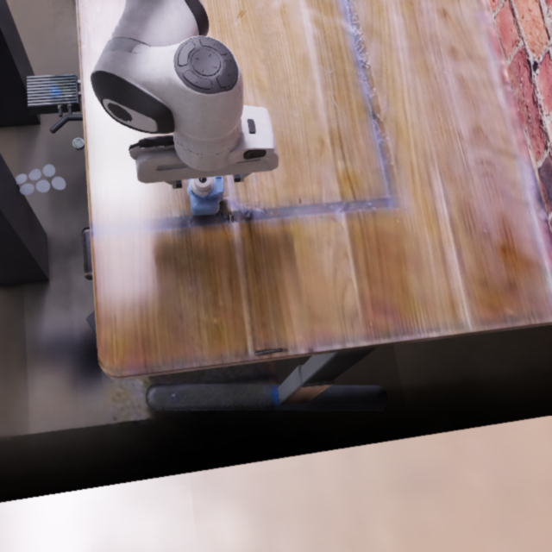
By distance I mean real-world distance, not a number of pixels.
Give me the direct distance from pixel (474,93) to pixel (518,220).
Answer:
around 25 cm
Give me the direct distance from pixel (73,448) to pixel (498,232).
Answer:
around 122 cm
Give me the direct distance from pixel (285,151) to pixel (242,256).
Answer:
around 20 cm
